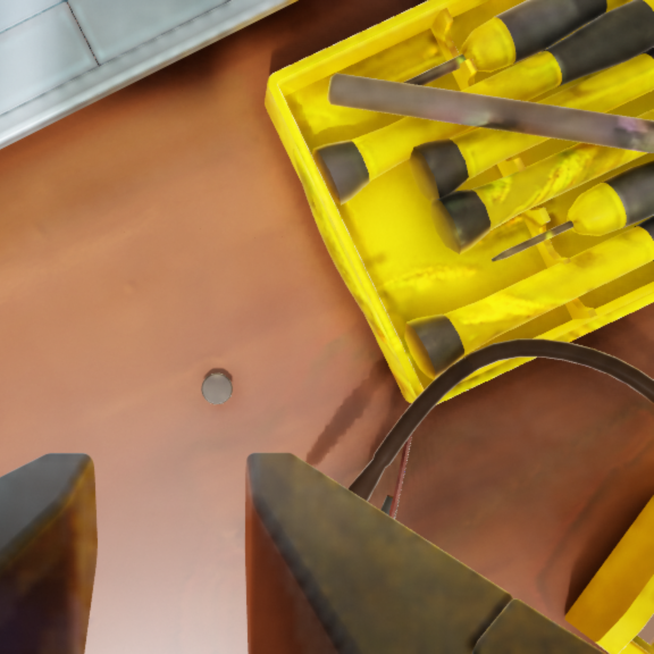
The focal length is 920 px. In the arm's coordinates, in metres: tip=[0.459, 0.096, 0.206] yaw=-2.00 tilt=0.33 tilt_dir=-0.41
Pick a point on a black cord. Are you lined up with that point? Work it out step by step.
Black cord: at (425, 404)
Where the gripper would land: (202, 423)
Offset right in the image ≈ 0.045 m
Offset up in the image ≈ 0.006 m
Image right, in the arm's axes = (cos(yaw), sin(yaw)) = (cos(-2.00), sin(-2.00)) = (-0.416, -0.909)
Image up, in the arm's axes = (-sin(yaw), cos(yaw)) = (0.909, -0.416)
Move = offset right × image right + offset up × image up = 0.045 × (-0.416, -0.909) + 0.006 × (0.909, -0.416) = (-0.013, -0.043) m
New position = tip + move = (0.459, 0.096) + (-0.013, -0.043) = (0.446, 0.053) m
Length of the move = √((-0.013)² + (-0.043)²) = 0.045 m
Lined up (within 0.02 m)? 0.045 ≥ 0.02, so no
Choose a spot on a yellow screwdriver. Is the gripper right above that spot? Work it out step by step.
Yellow screwdriver: at (459, 153)
Where the gripper would land: (202, 423)
Offset right in the image ≈ 0.054 m
Offset up in the image ≈ 0.058 m
Image right, in the arm's axes = (cos(yaw), sin(yaw)) = (cos(-2.00), sin(-2.00)) = (-0.416, -0.909)
Image up, in the arm's axes = (-sin(yaw), cos(yaw)) = (0.909, -0.416)
Move = offset right × image right + offset up × image up = 0.054 × (-0.416, -0.909) + 0.058 × (0.909, -0.416) = (0.030, -0.073) m
New position = tip + move = (0.459, 0.096) + (0.030, -0.073) = (0.489, 0.023) m
Length of the move = √(0.030² + (-0.073)²) = 0.079 m
Lined up (within 0.02 m)? 0.079 ≥ 0.02, so no
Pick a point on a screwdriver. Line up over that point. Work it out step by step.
Screwdriver: at (469, 327)
Where the gripper would land: (202, 423)
Offset right in the image ≈ 0.056 m
Offset up in the image ≈ 0.021 m
Image right, in the arm's axes = (cos(yaw), sin(yaw)) = (cos(-2.00), sin(-2.00)) = (-0.416, -0.909)
Image up, in the arm's axes = (-sin(yaw), cos(yaw)) = (0.909, -0.416)
Move = offset right × image right + offset up × image up = 0.056 × (-0.416, -0.909) + 0.021 × (0.909, -0.416) = (-0.004, -0.060) m
New position = tip + move = (0.459, 0.096) + (-0.004, -0.060) = (0.455, 0.036) m
Length of the move = √((-0.004)² + (-0.060)²) = 0.060 m
Lined up before the move (within 0.02 m)? 0.060 ≥ 0.02, so no
